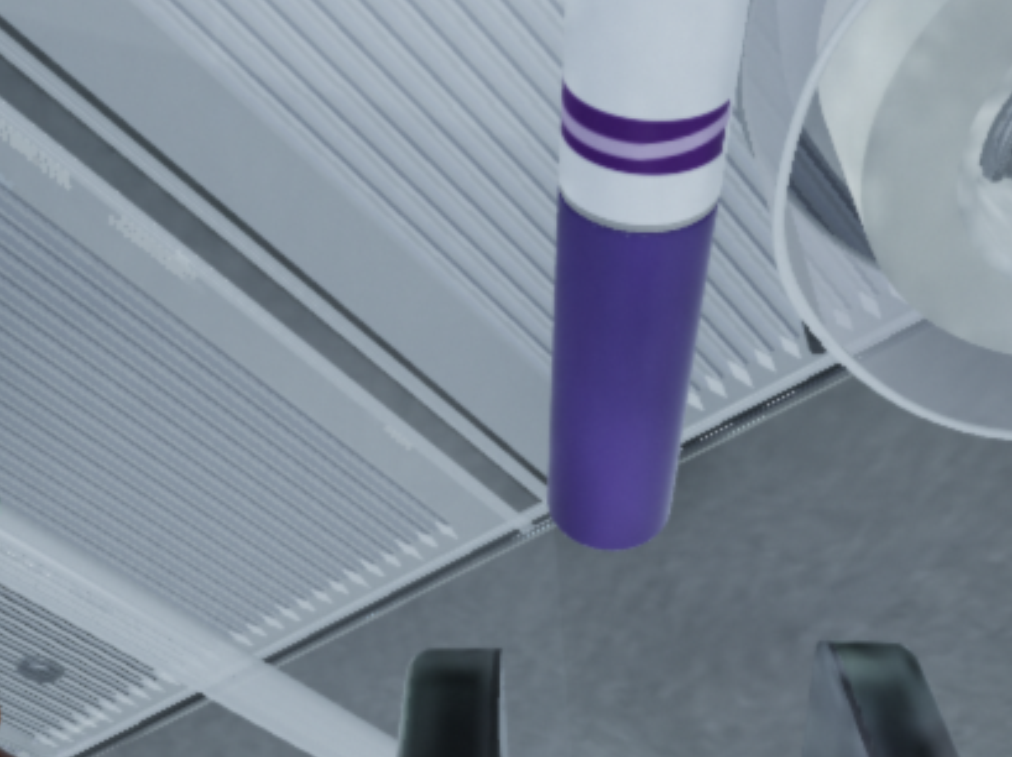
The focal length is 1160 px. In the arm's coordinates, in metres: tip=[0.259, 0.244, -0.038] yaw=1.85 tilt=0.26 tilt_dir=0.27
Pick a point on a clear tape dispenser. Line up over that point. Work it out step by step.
Clear tape dispenser: pixel (963, 263)
Where the gripper would land: (632, 419)
Offset right in the picture ≈ 0.026 m
Offset up in the picture ≈ 0.025 m
Picture right, in the arm's axes = (cos(yaw), sin(yaw)) = (cos(1.85), sin(1.85)) = (-0.276, 0.961)
Picture up, in the arm's axes = (-sin(yaw), cos(yaw)) = (-0.961, -0.276)
Move = offset right × picture right + offset up × picture up = 0.026 × (-0.276, 0.961) + 0.025 × (-0.961, -0.276) = (-0.031, 0.018) m
Target = tip + move = (0.259, 0.244) + (-0.031, 0.018) = (0.228, 0.262) m
Length of the move = √((-0.031)² + 0.018²) = 0.036 m
Lined up before moving (within 0.02 m)? 0.036 ≥ 0.02, so no
